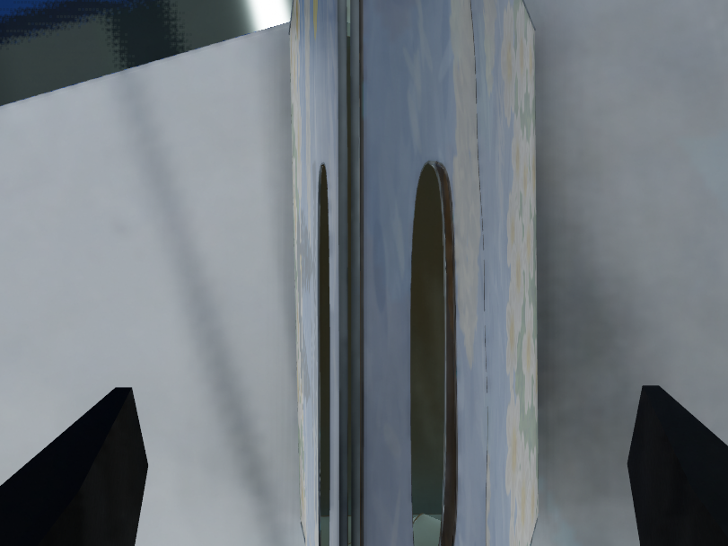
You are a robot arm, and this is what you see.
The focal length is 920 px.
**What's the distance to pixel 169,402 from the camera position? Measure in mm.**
229

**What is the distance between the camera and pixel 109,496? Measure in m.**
0.078

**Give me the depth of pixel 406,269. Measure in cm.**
8.2

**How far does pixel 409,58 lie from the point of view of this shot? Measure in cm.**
8.2

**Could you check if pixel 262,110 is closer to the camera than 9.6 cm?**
No

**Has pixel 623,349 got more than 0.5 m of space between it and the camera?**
No

